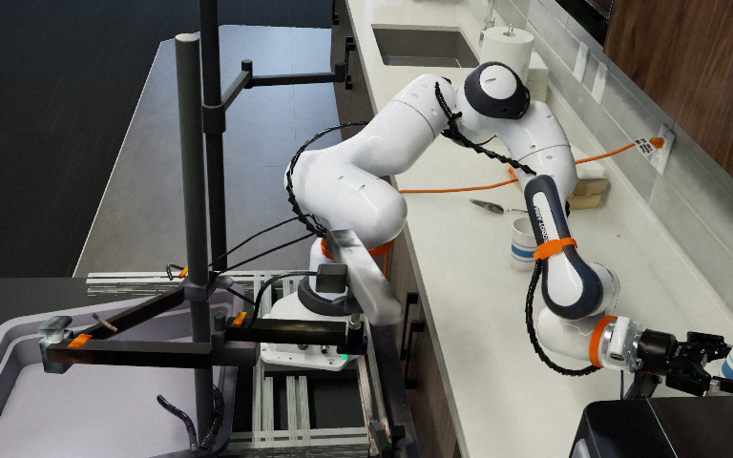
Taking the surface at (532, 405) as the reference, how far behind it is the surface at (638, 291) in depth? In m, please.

approx. 0.35 meters

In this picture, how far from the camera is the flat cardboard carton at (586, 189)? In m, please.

approx. 2.11 meters

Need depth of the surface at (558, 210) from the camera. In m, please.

approx. 1.32 meters

